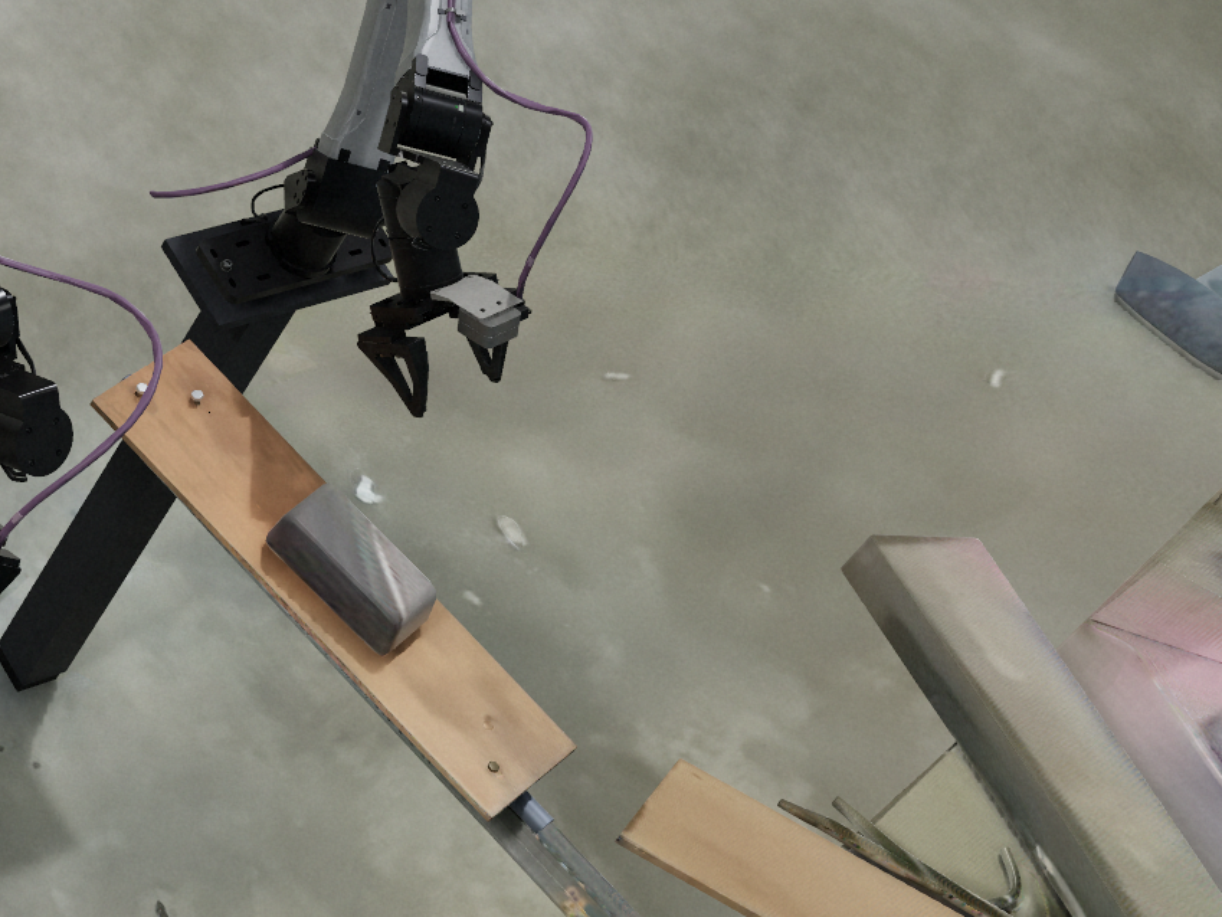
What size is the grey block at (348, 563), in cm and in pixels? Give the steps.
Physical size: about 15.0 cm
Edges: (293, 508), (415, 630)
Size in the image = sqrt((415 - 293)^2 + (630 - 508)^2) = 173 px
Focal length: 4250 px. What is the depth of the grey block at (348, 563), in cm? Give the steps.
Depth = focal length * physical size / size in the image = 4250 * 15.0 / 173 = 368.5 cm
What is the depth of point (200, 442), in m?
3.73
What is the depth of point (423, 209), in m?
3.61
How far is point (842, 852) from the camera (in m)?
3.74
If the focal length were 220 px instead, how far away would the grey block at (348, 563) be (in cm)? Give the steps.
Depth = focal length * physical size / size in the image = 220 * 15.0 / 173 = 19.1 cm
